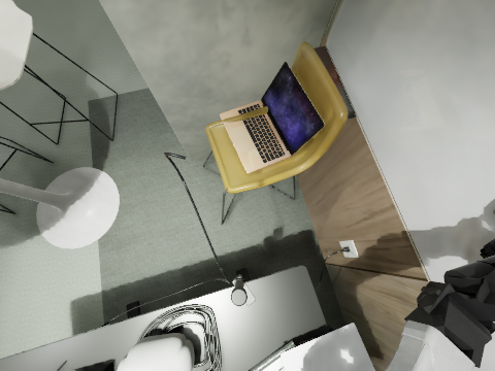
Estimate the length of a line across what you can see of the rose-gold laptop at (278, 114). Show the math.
Real size ≈ 34.1 cm
Edges: (233, 143), (308, 96)
Size in pixels = √((308 − 233)² + (143 − 96)²) = 89 px
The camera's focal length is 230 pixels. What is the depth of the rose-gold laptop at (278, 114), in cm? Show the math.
Distance from the camera = focal length × real size / size in pixels = 230 × 34.1 / 89 = 88.1 cm
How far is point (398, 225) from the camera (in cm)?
76.1
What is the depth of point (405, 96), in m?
0.616
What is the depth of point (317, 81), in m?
0.808
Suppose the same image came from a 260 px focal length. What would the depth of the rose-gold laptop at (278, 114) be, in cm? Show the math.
Distance from the camera = focal length × real size / size in pixels = 260 × 34.1 / 89 = 99.6 cm
